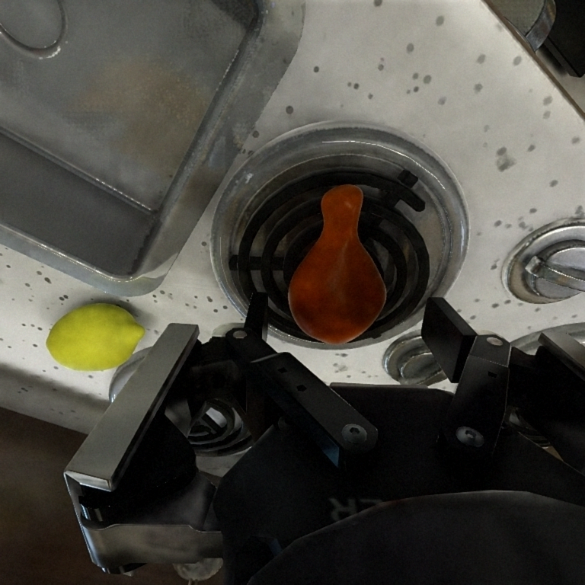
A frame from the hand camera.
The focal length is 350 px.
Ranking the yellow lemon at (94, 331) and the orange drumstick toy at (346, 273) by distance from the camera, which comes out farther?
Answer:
yellow lemon
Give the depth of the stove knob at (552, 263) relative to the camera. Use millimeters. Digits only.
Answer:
178
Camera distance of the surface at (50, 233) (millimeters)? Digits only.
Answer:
194
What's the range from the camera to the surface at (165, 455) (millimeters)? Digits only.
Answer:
77
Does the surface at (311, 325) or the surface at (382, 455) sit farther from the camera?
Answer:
surface at (311, 325)
